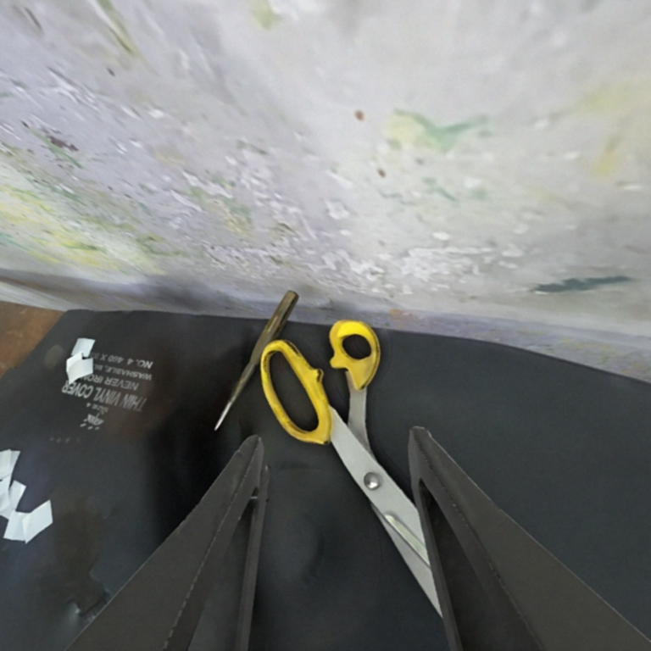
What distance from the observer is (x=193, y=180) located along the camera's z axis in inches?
6.67

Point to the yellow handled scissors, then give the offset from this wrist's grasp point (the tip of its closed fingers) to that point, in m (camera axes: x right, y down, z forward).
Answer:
[355, 455], offset (0.017, 0.049, 0.101)

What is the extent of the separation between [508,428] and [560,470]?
0.105 ft

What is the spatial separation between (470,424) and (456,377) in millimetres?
31

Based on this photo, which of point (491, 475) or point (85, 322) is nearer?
point (491, 475)

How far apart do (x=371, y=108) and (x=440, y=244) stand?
85 mm

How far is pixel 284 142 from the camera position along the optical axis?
129 millimetres

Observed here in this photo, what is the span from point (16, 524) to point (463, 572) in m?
0.40

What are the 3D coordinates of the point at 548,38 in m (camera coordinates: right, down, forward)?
(0.059, -0.076, 0.077)

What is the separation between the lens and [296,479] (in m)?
0.21

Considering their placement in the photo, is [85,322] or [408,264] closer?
[408,264]

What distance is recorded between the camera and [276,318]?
0.832 ft

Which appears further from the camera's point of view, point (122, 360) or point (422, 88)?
point (122, 360)

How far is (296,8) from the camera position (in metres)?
0.08

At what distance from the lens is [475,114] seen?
9.9 cm

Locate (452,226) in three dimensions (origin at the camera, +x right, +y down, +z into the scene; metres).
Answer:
(0.066, -0.052, 0.151)

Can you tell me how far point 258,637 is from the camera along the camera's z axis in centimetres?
18.4

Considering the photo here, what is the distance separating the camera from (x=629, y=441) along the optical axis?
0.540 ft
